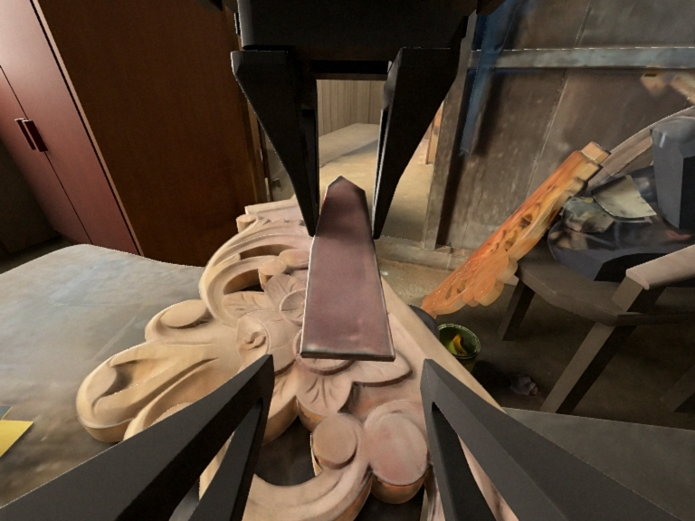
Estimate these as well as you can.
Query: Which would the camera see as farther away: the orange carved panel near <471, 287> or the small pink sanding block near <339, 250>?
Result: the orange carved panel
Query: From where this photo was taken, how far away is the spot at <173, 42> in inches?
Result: 34 inches
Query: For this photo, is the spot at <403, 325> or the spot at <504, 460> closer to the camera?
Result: the spot at <504, 460>
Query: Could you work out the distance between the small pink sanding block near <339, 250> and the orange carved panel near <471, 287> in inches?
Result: 25 inches
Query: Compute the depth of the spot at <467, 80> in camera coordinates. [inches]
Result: 36 inches
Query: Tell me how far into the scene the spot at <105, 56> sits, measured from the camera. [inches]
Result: 29 inches
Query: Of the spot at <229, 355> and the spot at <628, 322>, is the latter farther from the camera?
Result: yep
